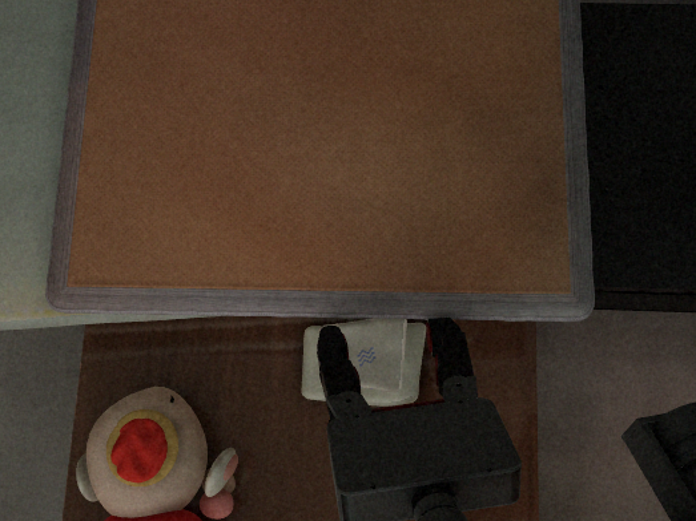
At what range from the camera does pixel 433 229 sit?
1.01m

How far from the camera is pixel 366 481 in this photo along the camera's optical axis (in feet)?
2.42

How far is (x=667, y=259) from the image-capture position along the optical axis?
1291mm

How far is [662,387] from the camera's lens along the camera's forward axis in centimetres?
164.6

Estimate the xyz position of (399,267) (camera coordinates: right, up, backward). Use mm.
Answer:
(65, -9, -995)

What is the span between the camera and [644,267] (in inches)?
50.74

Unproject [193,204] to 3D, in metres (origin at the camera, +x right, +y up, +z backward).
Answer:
(-0.198, 0.072, -1.024)

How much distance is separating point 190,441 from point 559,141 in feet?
2.09

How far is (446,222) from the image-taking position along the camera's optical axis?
1008mm

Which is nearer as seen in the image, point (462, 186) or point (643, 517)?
point (462, 186)

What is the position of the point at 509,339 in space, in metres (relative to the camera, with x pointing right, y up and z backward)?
(0.245, -0.121, -1.212)

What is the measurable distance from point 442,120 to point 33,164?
1.859 ft

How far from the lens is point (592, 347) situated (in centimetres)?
167.1

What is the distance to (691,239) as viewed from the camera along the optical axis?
1.30 meters

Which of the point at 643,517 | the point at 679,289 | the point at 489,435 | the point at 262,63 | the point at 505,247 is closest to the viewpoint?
the point at 489,435

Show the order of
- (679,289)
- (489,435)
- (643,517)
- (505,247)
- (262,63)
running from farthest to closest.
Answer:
(643,517)
(679,289)
(262,63)
(505,247)
(489,435)

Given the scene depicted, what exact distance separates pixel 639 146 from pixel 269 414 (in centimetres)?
75.3

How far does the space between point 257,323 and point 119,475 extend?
0.31 metres

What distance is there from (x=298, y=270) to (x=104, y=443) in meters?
0.35

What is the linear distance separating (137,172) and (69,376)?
0.81 meters

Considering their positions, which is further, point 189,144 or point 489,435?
point 189,144

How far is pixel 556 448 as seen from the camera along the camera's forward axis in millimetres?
1621
